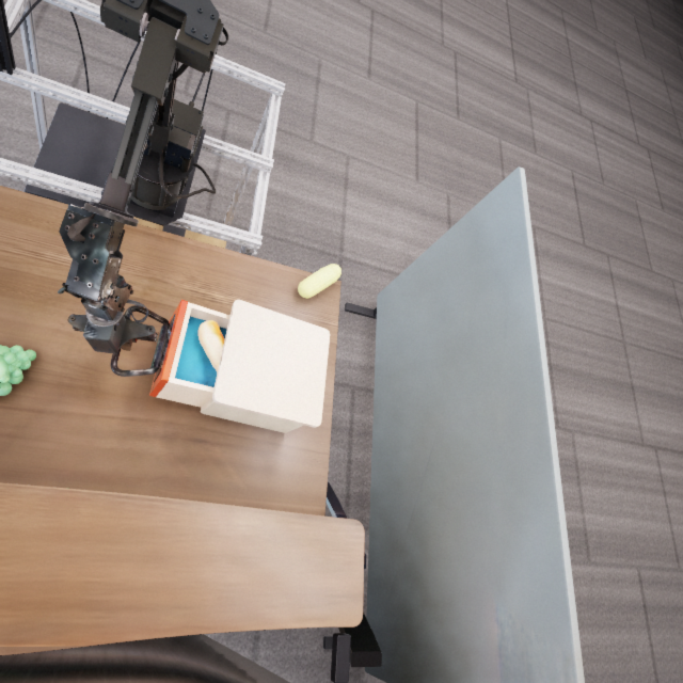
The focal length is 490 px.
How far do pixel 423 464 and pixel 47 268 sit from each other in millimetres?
965

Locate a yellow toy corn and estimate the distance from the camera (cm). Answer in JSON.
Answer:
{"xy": [315, 287], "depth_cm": 85.6}

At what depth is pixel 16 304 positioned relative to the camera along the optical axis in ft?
2.232

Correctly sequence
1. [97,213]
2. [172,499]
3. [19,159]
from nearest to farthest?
1. [97,213]
2. [172,499]
3. [19,159]

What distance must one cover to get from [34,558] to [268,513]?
0.241 meters

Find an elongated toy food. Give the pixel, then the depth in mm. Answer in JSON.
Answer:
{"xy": [212, 332], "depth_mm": 673}

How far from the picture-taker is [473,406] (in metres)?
1.155

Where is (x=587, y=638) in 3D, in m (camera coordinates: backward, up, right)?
(-1.717, -1.034, 0.856)

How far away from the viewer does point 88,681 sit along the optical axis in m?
0.517

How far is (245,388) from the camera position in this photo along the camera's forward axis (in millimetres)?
654

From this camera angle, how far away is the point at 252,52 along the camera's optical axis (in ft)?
6.683

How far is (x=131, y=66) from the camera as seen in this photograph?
176.7 centimetres

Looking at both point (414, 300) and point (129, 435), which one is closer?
point (129, 435)

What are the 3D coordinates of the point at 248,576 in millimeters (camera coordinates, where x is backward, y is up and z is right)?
(-563, -268, -107)

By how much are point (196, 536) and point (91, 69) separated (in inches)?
69.42

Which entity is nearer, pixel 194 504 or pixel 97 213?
pixel 97 213

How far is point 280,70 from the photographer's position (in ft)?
6.779

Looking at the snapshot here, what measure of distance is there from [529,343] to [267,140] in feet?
2.233

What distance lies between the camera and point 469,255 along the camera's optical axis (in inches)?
51.49

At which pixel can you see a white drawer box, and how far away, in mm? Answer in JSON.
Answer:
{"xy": [294, 371], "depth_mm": 697}
